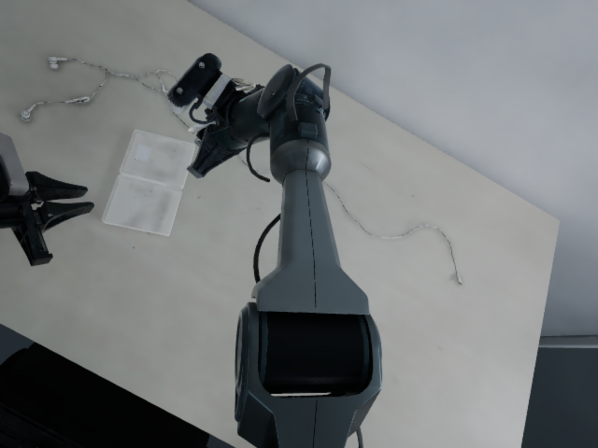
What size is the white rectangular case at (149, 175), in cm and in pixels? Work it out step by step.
Physical size ~ 18.2 cm
Opposite edges: (134, 229), (162, 135)
Size in the image = sqrt((162 - 134)**2 + (229 - 135)**2) = 98 px
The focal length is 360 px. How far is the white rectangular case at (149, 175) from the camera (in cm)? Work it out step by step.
Depth = focal length * physical size / size in the image = 360 * 18.2 / 98 = 66.9 cm
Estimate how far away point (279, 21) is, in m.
0.714
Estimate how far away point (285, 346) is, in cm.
22.9
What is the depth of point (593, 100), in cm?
56.9
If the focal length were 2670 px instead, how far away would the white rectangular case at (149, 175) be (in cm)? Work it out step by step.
Depth = focal length * physical size / size in the image = 2670 * 18.2 / 98 = 495.9 cm
